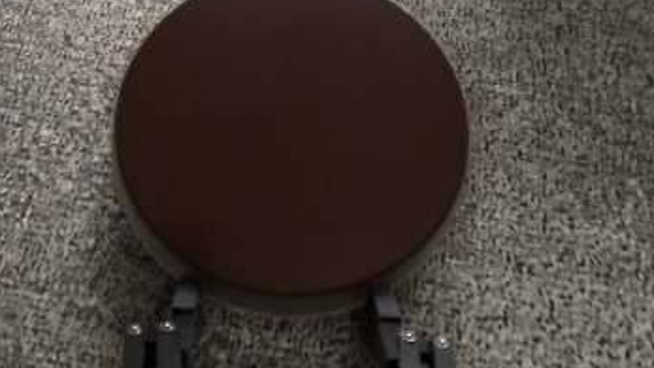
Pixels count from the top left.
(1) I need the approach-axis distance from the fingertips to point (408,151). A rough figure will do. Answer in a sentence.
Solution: To be level with point (408,151), the gripper must still advance 1 inch.
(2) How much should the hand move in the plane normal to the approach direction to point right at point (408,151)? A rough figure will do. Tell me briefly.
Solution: You'd move 2 inches right and 2 inches up.
